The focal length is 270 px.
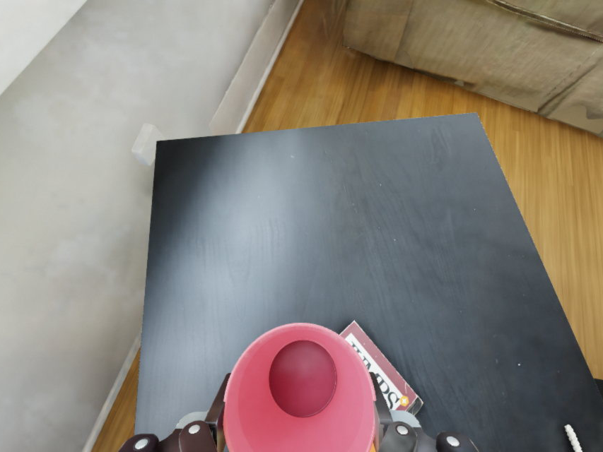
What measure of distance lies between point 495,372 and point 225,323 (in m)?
0.341

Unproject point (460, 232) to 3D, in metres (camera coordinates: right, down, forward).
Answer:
(0.234, 0.010, 0.386)

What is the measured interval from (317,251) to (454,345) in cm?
21.2

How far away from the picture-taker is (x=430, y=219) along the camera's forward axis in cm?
39.3

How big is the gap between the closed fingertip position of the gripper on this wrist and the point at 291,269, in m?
0.205

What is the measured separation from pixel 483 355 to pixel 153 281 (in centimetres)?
43.7

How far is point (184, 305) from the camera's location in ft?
1.154

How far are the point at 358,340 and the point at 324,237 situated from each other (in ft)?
0.465

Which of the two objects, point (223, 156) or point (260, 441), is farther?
point (223, 156)

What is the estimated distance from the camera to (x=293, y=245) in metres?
0.379

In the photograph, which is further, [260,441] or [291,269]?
[291,269]

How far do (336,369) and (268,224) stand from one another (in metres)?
0.228

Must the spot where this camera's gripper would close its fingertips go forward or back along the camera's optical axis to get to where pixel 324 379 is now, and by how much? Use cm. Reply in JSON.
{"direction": "forward", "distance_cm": 4.0}

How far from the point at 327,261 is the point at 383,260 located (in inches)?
3.09

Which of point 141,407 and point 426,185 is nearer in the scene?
point 141,407

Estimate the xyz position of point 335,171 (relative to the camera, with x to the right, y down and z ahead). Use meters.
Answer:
(0.054, -0.087, 0.421)

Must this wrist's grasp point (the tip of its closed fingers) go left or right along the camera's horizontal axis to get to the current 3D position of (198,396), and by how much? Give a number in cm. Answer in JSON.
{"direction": "left", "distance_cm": 12.1}

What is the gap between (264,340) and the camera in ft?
0.488

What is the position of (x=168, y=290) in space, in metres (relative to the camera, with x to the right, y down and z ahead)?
(-0.175, 0.085, 0.358)

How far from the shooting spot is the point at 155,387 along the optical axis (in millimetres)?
320

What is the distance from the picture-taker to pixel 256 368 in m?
0.176

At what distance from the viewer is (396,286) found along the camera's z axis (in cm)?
35.9

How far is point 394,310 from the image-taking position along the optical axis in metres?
0.349

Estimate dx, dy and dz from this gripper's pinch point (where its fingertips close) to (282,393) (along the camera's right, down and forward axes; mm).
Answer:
(-15, 33, 37)

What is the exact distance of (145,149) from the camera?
553 mm
